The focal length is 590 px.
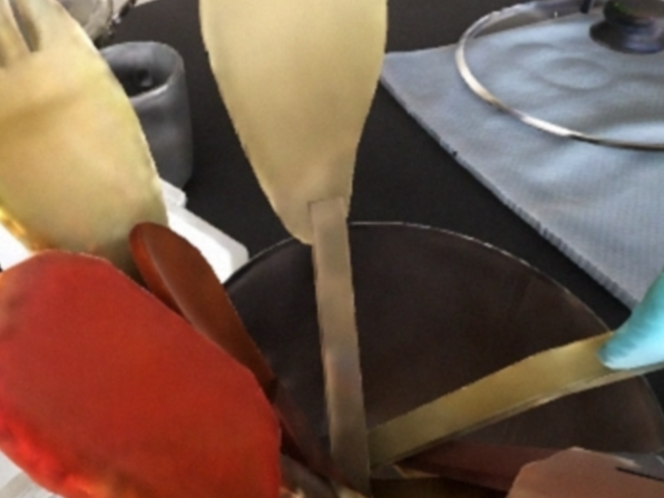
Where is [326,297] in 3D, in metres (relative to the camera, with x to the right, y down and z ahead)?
(-0.003, 0.017, 0.210)

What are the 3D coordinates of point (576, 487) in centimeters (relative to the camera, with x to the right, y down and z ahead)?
(3.8, 3.8, 10.6)

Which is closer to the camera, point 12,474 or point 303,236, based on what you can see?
point 303,236

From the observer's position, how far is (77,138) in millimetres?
151

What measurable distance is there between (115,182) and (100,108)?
2.2 centimetres

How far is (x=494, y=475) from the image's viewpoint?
0.561 feet

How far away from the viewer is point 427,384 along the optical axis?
282mm

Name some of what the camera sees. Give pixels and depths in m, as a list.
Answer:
- slotted light wooden utensil (60, 186): 0.143 m
- red utensil (155, 389): 0.127 m

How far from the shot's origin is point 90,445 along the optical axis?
103 mm

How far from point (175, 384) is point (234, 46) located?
0.110 meters

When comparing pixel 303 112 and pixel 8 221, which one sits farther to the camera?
pixel 303 112

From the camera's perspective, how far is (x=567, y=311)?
0.657 ft

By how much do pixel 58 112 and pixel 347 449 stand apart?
0.151m

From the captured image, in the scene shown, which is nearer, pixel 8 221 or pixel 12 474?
pixel 8 221

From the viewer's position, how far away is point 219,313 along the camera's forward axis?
0.583ft

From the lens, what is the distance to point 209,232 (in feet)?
0.901

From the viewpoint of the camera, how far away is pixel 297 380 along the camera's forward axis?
0.276 metres

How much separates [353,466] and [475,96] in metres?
0.405
